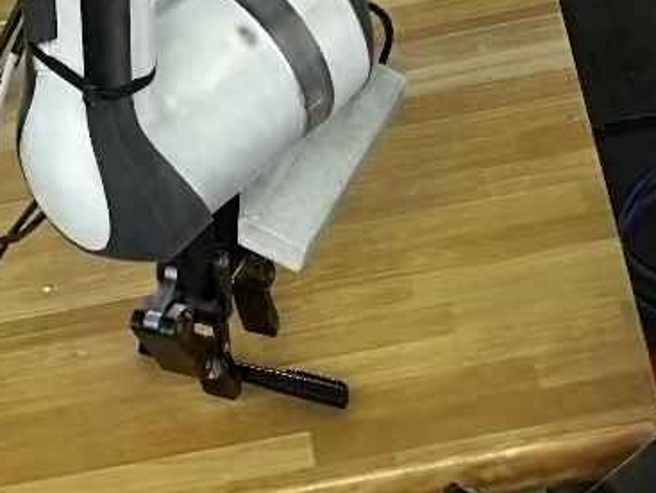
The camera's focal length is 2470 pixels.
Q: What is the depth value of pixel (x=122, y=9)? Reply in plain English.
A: Looks like 1.03m.
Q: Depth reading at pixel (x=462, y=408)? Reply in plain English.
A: Its depth is about 1.38m.
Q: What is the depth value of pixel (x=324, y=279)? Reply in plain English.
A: Looks like 1.48m.
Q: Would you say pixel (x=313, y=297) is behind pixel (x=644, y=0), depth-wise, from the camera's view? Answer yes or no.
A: No.
